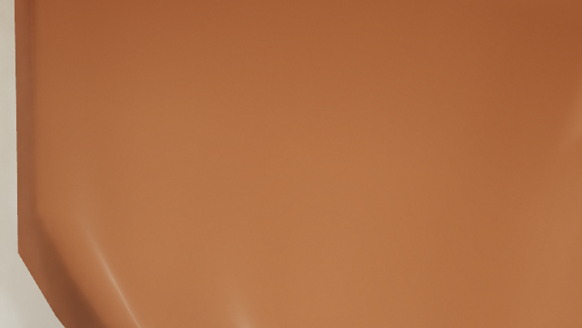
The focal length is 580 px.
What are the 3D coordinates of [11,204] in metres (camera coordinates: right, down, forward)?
(-0.232, 0.034, 0.483)

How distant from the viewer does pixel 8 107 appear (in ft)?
1.51

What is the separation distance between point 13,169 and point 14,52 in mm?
95

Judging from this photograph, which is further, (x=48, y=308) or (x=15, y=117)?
(x=48, y=308)

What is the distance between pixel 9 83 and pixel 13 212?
0.355ft

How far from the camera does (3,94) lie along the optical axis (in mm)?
454

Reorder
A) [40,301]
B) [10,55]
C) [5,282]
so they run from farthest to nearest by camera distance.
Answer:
[40,301], [5,282], [10,55]

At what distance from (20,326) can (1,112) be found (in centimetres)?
19.6

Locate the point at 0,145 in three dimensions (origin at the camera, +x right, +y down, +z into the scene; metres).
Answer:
(-0.230, -0.015, 0.461)

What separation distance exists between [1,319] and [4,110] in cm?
18.0

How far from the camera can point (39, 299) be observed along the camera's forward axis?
533 millimetres

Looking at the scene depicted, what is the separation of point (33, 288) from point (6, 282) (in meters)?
0.03

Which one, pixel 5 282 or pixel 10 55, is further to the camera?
pixel 5 282

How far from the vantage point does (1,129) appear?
18.08 inches

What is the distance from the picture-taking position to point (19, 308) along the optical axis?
0.51 m

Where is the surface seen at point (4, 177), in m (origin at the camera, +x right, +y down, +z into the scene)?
(-0.232, 0.011, 0.471)

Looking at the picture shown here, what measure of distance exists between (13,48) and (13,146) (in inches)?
3.08

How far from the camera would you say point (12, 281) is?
50.0 centimetres

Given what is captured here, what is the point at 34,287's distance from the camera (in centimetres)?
52.4

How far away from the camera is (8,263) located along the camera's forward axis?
492mm

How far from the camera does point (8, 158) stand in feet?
1.54

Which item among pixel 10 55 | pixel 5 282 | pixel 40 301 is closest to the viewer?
pixel 10 55
